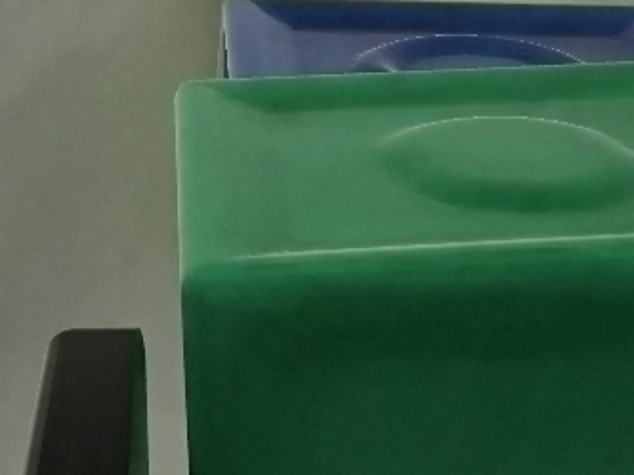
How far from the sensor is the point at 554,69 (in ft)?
0.613

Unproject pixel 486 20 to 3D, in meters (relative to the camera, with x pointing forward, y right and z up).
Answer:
(0.237, 0.020, 0.025)

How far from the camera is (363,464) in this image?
5.68 inches

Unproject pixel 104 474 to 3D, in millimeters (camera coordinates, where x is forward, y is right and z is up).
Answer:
(135, -14, -15)

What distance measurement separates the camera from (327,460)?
5.67 inches

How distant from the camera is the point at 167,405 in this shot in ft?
1.040

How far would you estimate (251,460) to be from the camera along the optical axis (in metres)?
0.142

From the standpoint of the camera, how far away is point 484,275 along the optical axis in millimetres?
139

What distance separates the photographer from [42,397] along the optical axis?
14.6cm

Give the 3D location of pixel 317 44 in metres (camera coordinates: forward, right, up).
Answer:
(0.227, 0.000, 0.021)

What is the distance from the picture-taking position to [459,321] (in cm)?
14.0

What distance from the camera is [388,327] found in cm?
14.0
